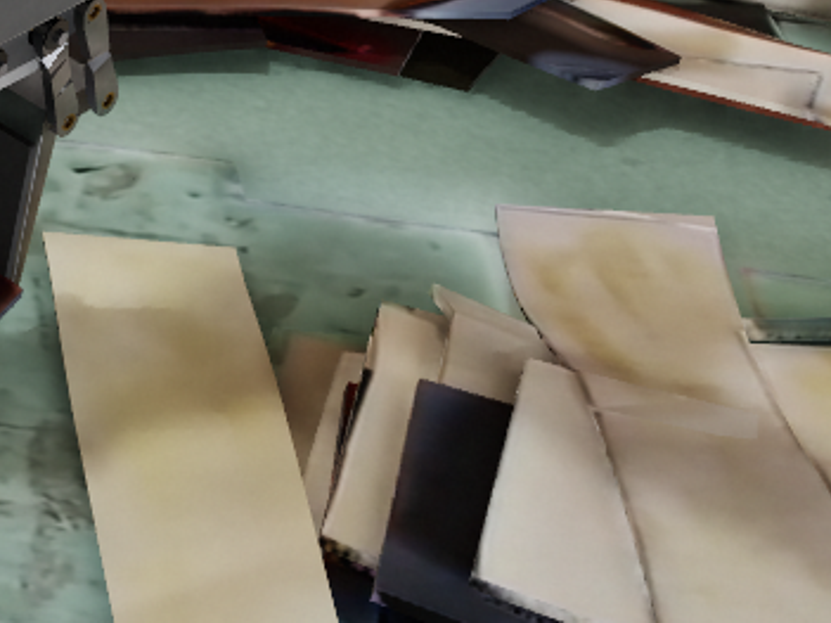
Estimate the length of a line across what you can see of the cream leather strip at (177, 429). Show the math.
True span: about 6.5 cm
Edges: (80, 449), (283, 408)
Span in pixels = sqrt((283 - 80)^2 + (449 - 408)^2) = 207 px
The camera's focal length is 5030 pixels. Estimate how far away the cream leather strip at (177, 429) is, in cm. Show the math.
Depth = focal length * true span / span in pixels = 5030 * 6.5 / 207 = 157.9 cm
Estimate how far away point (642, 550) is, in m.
1.518
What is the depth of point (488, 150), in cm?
174.2
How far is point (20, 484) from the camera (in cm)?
154.5
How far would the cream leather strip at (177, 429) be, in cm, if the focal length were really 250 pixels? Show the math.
Depth = focal length * true span / span in pixels = 250 * 6.5 / 207 = 7.9 cm
